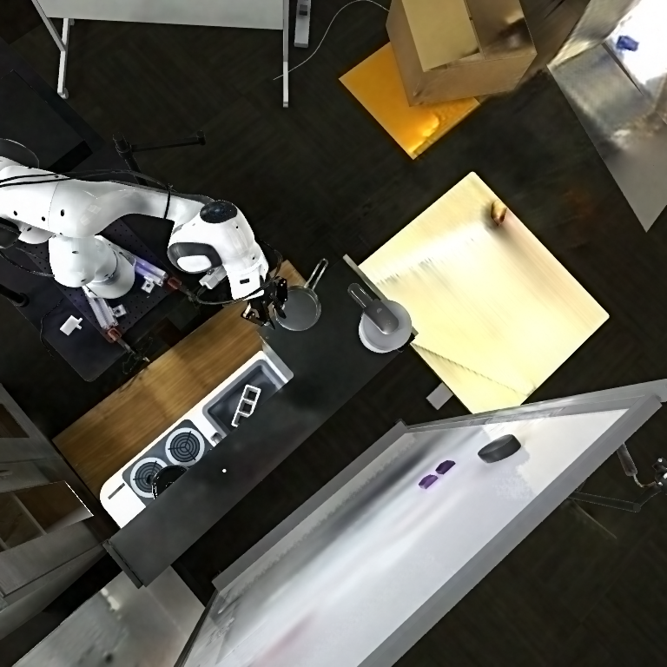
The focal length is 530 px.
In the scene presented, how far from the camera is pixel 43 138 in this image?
1.774m

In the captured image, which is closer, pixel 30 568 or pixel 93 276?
pixel 93 276

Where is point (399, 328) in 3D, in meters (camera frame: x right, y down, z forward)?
(0.161, -0.012, 1.286)

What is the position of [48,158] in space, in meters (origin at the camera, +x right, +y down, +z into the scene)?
(-0.949, -0.582, 1.761)

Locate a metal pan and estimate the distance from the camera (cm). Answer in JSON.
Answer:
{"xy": [300, 299], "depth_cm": 137.2}

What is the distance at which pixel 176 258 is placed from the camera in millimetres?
1054

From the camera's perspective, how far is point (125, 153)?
154.6 cm

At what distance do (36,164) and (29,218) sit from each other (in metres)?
0.164

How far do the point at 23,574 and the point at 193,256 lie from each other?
1.130 meters

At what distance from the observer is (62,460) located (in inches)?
93.20

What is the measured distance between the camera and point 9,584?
4.662ft

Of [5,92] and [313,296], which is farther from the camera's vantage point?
[5,92]

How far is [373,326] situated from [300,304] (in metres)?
0.212

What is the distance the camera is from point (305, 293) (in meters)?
1.376

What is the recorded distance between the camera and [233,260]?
107.2cm

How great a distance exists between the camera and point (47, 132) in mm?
1779

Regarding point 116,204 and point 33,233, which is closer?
point 116,204

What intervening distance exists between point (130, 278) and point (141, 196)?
670mm
